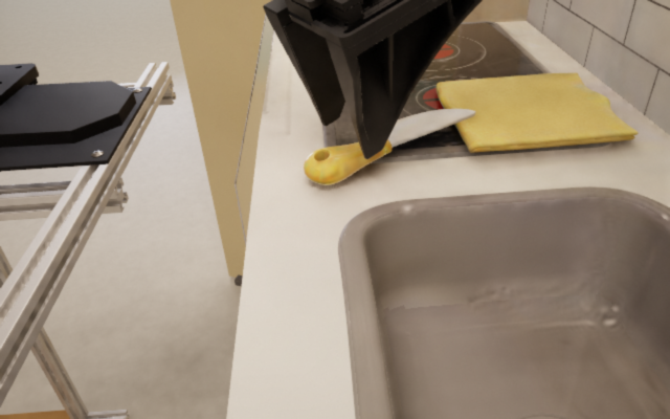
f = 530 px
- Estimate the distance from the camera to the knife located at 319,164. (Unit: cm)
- 31.1cm
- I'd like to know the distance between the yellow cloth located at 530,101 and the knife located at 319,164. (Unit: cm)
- 17.5cm
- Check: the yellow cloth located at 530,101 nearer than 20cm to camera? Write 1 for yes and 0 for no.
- 0
